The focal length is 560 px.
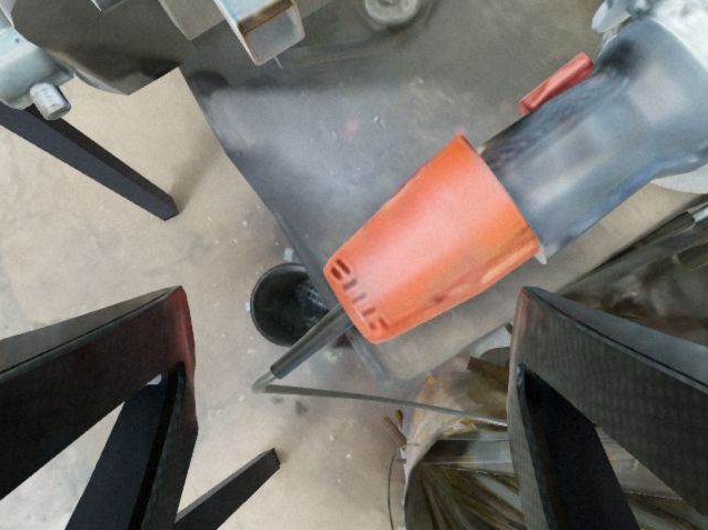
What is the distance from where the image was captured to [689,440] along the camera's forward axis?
0.136ft

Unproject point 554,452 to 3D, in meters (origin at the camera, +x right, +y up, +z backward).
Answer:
(0.026, -0.024, -0.072)

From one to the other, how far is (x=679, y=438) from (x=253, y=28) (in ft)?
0.522

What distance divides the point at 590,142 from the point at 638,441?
23.1 centimetres

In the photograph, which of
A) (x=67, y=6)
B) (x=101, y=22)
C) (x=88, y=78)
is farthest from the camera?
(x=88, y=78)

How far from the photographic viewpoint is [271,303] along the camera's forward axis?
1.187 metres

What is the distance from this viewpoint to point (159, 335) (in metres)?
0.071

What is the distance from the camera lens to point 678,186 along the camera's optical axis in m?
0.309

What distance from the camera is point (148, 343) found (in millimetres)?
68

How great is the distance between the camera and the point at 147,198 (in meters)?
1.182

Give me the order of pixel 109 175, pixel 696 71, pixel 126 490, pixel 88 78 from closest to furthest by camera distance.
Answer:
pixel 126 490, pixel 696 71, pixel 88 78, pixel 109 175

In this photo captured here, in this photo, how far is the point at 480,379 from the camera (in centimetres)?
77.1

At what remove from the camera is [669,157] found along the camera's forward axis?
25.2 cm

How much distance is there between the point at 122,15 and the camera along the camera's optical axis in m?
0.293

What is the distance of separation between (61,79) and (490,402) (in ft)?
2.069

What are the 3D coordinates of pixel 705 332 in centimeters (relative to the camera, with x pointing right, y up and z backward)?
(35.5, -6.8, -56.9)

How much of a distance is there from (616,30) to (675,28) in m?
0.073

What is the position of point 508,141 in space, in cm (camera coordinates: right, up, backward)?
(7.4, 5.9, -26.9)

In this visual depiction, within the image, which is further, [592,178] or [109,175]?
[109,175]

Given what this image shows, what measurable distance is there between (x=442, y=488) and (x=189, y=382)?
0.896m

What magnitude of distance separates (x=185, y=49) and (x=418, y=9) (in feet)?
0.472

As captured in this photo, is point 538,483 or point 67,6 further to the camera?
point 67,6

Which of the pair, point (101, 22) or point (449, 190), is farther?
point (101, 22)
